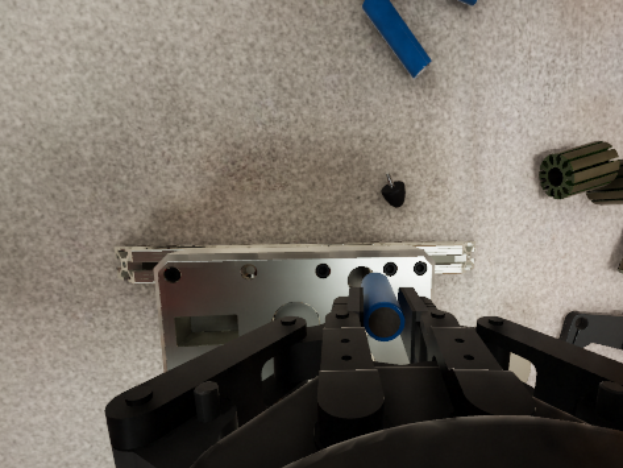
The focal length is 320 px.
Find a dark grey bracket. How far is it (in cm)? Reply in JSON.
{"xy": [618, 330], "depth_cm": 30.8}
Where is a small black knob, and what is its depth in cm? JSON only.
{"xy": [395, 191], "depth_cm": 25.3}
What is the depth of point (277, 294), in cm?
20.8
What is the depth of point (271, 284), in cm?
20.7
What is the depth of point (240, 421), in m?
0.086
